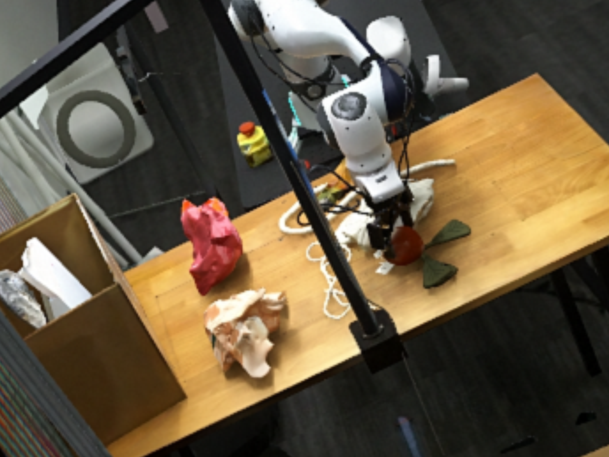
camera depth of the packing material at (69, 289) - 2.55 metres
estimated depth of the spot at (335, 229) - 2.74 metres
the radish plush toy at (436, 275) camera range - 2.48 metres
more distant: the spot at (7, 411) or the crumpled cloth at (252, 323) - the spot at (7, 411)
depth to the spot at (229, 82) - 3.63 metres
depth of the pink cloth at (204, 234) - 2.70 metres
